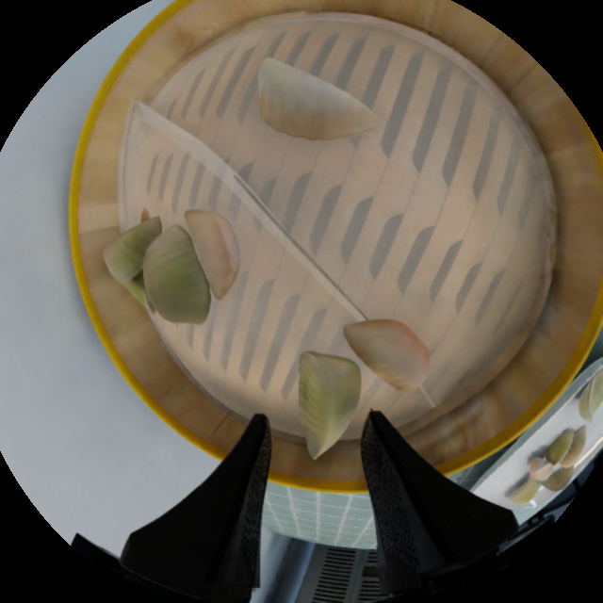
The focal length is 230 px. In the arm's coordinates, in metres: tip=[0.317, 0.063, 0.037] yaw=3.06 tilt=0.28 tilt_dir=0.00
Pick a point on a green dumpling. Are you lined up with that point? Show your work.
Green dumpling: at (325, 412)
Going straight down, the gripper lands at: (322, 412)
Error right in the picture ≈ 0.002 m
Error up in the picture ≈ 0.002 m
Picture right, in the arm's axes = (cos(yaw), sin(yaw)) = (cos(3.06), sin(3.06)) = (-0.997, 0.082)
Picture up, in the arm's axes = (-sin(yaw), cos(yaw)) = (-0.082, -0.997)
Move = error right × picture right + error up × picture up = 0.002 × (-0.997, 0.082) + 0.002 × (-0.082, -0.997) = (-0.002, -0.002) m
Target = tip + move = (0.317, 0.063) + (-0.002, -0.002) = (0.315, 0.061) m
Length of the move = √((-0.002)² + (-0.002)²) = 0.003 m
Lined up (within 0.02 m)? 0.003 < 0.02, so yes
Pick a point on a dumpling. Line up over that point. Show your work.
Dumpling: at (289, 108)
Going straight down, the gripper lands at: (322, 412)
Error right in the picture ≈ -0.016 m
Error up in the picture ≈ 0.124 m
Picture right, in the arm's axes = (cos(yaw), sin(yaw)) = (cos(3.06), sin(3.06)) = (-0.997, 0.082)
Picture up, in the arm's axes = (-sin(yaw), cos(yaw)) = (-0.082, -0.997)
Move = error right × picture right + error up × picture up = -0.016 × (-0.997, 0.082) + 0.124 × (-0.082, -0.997) = (0.006, -0.125) m
Target = tip + move = (0.317, 0.063) + (0.006, -0.125) = (0.323, -0.062) m
Length of the move = √(0.006² + (-0.125)²) = 0.125 m
Already lined up (within 0.02 m)? 0.125 ≥ 0.02, so no
